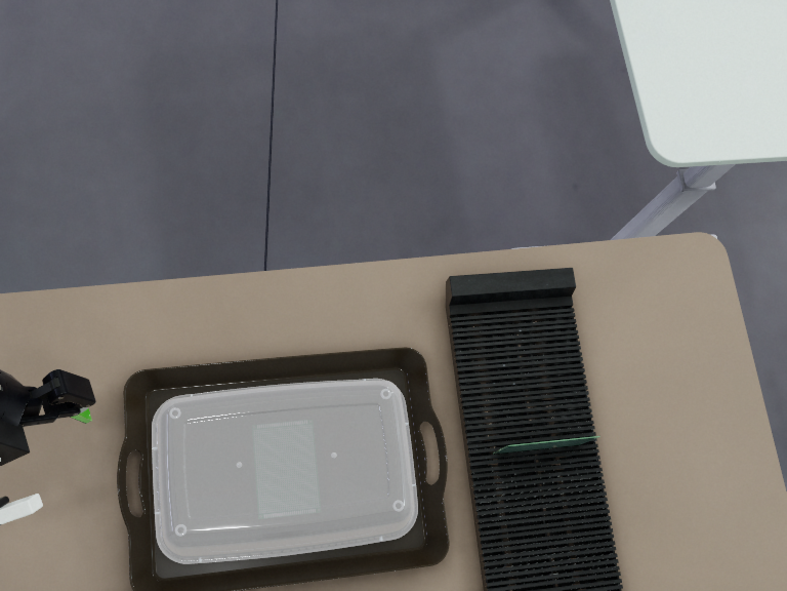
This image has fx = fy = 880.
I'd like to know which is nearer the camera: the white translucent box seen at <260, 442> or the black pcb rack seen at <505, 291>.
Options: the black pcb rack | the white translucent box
the white translucent box

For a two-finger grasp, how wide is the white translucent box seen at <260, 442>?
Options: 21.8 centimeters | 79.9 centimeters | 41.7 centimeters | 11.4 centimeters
21.8 centimeters

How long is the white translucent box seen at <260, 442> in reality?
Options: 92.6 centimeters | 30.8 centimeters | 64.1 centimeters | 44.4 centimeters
30.8 centimeters

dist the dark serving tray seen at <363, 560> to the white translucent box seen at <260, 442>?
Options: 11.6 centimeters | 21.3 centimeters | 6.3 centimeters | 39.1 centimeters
21.3 centimeters

